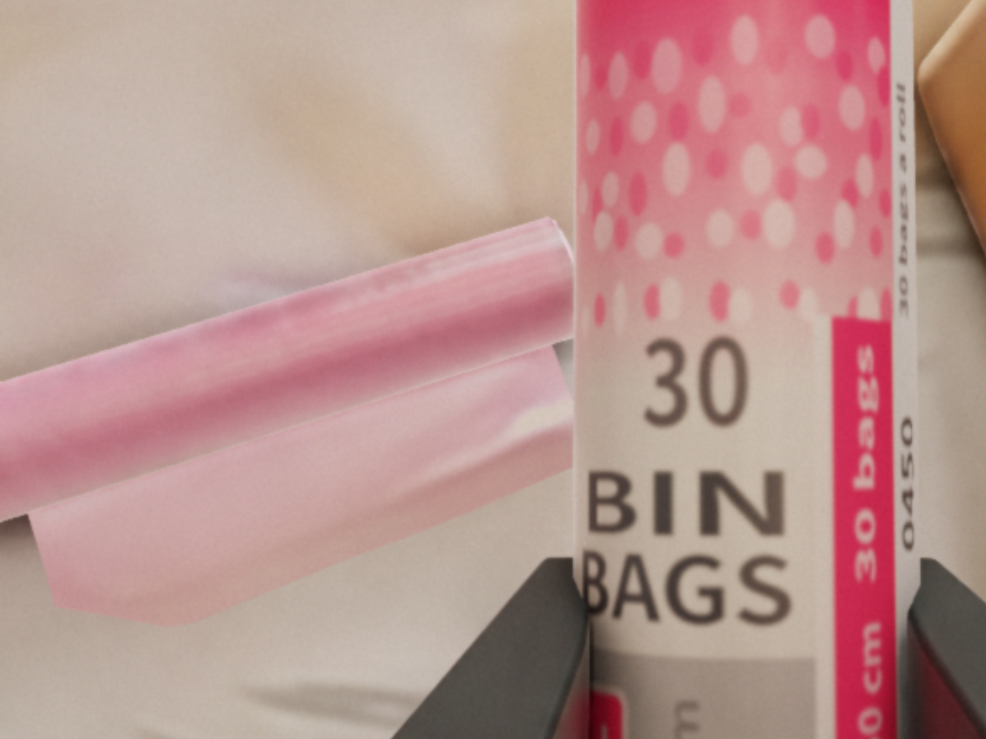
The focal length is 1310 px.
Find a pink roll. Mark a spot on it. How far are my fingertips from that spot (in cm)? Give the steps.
Where the fingertips would meet: at (721, 610), depth ~ 11.0 cm
Pink roll: at (316, 430), depth ~ 26.0 cm
Ahead = object depth - fingertip depth = 26.0 - 11.0 = 15.0 cm
Right of the fingertips ~ -7.2 cm
Down from the fingertips ~ -1.1 cm
Straight-line distance = sqrt(ahead**2 + right**2 + down**2) = sqrt(15.0**2 + (-7.2)**2 + (-1.1)**2) = 16.7 cm
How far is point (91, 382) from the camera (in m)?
0.238
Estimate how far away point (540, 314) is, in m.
0.254
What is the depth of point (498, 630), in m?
0.094
